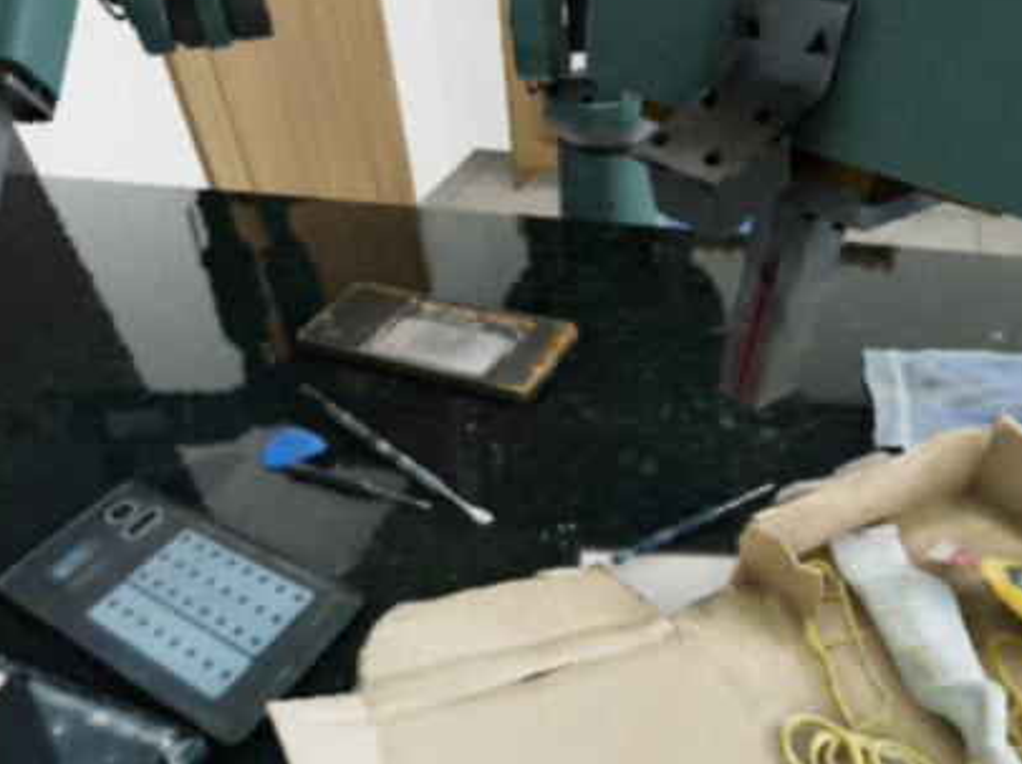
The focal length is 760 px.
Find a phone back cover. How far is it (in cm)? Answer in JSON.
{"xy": [225, 601], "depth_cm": 31.9}
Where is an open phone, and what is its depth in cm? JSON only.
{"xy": [528, 364], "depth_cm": 41.4}
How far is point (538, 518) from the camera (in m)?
0.339
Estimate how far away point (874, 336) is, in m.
0.414
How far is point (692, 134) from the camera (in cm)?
17.3
